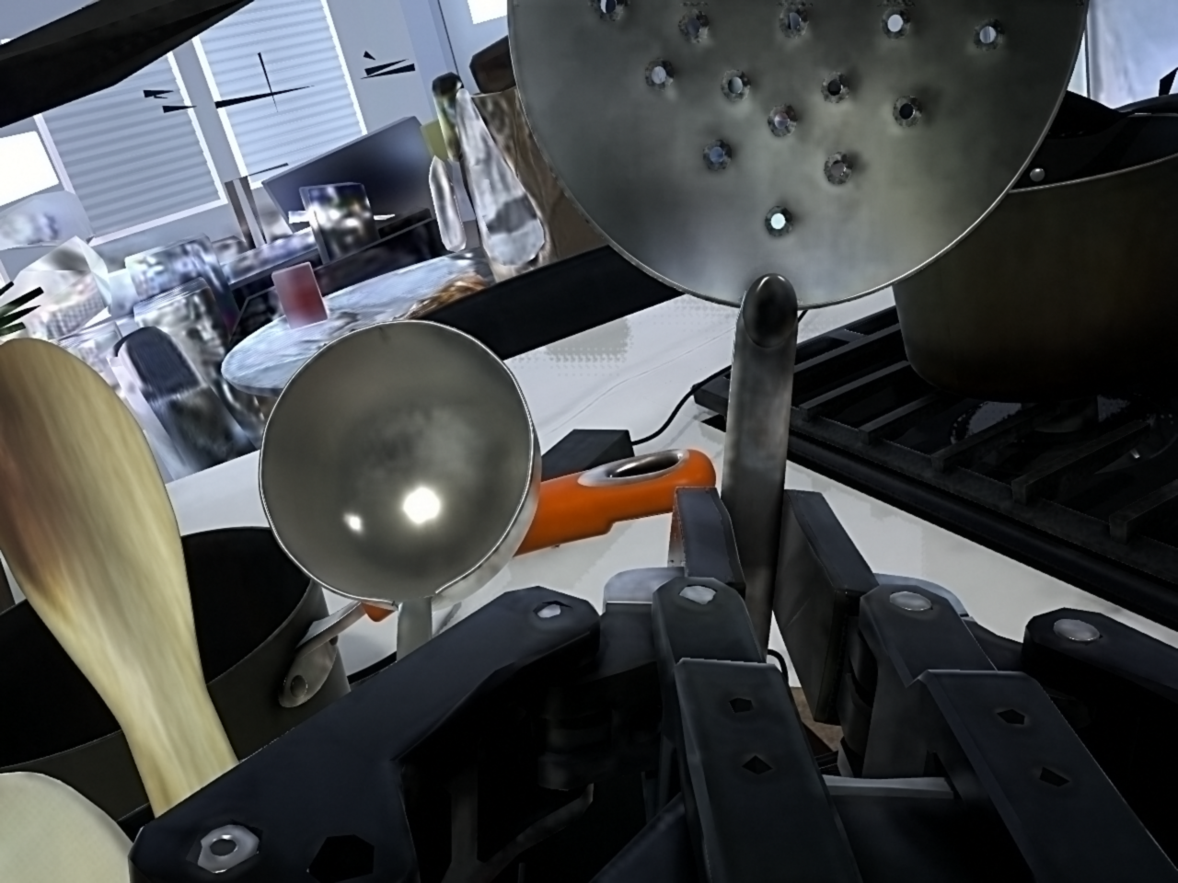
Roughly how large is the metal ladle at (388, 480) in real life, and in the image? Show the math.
Real size ≈ 7.0 cm
Endpoints: (300, 569), (505, 364)
Size in pixels = √((505 - 300)² + (569 - 364)²) = 290 px
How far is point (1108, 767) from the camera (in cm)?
12.7
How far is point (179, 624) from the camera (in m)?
0.224
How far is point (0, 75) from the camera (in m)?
0.054
